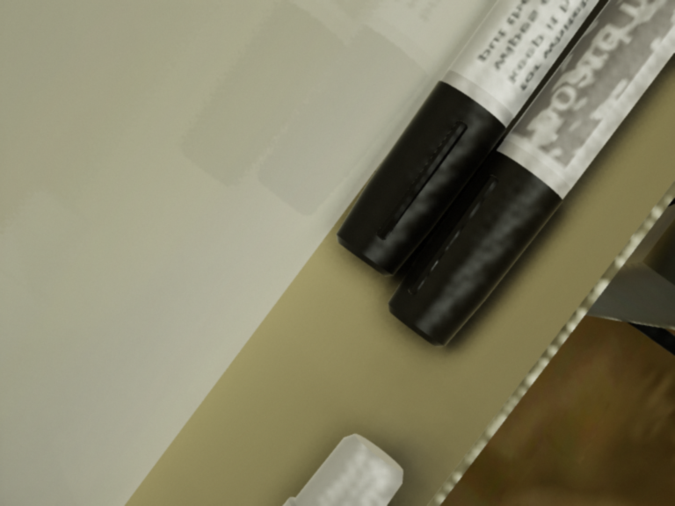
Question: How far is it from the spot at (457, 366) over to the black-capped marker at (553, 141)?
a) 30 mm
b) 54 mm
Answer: b) 54 mm

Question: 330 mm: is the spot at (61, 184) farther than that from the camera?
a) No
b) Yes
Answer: a) No

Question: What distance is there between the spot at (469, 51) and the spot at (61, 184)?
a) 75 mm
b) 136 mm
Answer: b) 136 mm

